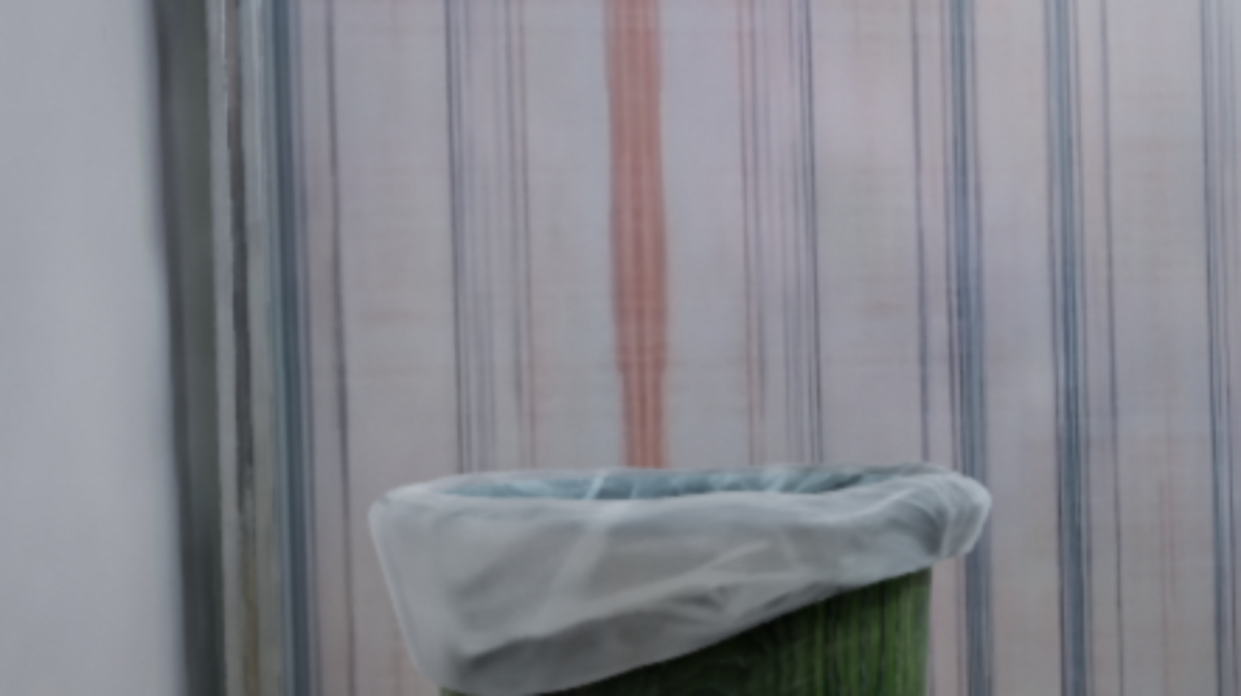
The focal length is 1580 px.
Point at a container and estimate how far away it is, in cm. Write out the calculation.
Location: (501, 582)
Edge pixels: (390, 592), (962, 554)
Span in pixels = sqrt((962 - 390)^2 + (592 - 554)^2) = 573 px
Real span: about 22.5 cm
Depth = focal length * real span / span in pixels = 1580 * 22.5 / 573 = 62.0 cm
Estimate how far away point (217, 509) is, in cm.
109.3
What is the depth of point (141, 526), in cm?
91.0
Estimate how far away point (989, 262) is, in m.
1.100
